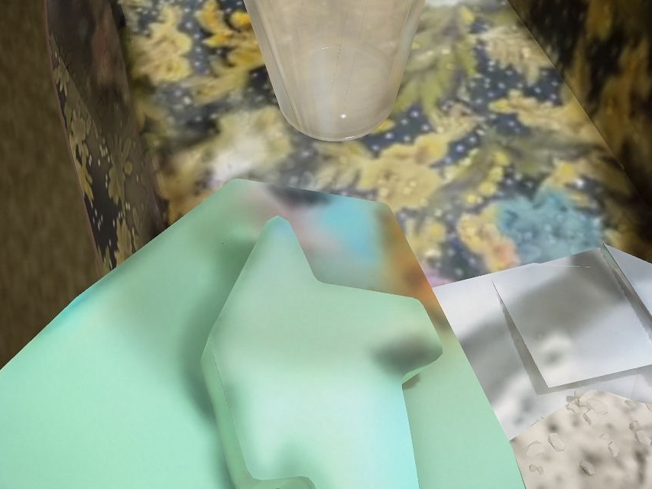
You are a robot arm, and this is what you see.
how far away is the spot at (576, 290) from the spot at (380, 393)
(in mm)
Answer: 130 mm
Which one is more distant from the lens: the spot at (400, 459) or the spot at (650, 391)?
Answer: the spot at (650, 391)
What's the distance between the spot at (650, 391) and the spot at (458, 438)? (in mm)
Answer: 129 mm
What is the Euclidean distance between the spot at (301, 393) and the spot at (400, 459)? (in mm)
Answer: 19 mm
